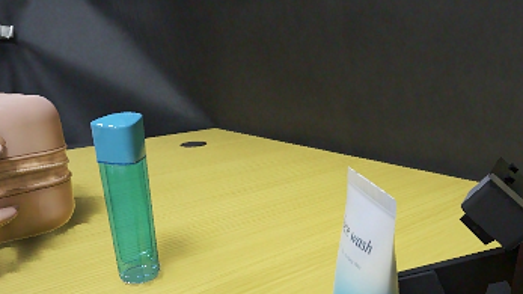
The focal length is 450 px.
> How far off is the translucent bottle at pixel (128, 225) from whoever took this picture in centimetres?
36.2 centimetres
> What's the translucent bottle at pixel (128, 225)'s width in centimetres?
3.5 centimetres
> Measure longest side of the translucent bottle at pixel (128, 225). Give it in centimetres.
10.2 centimetres
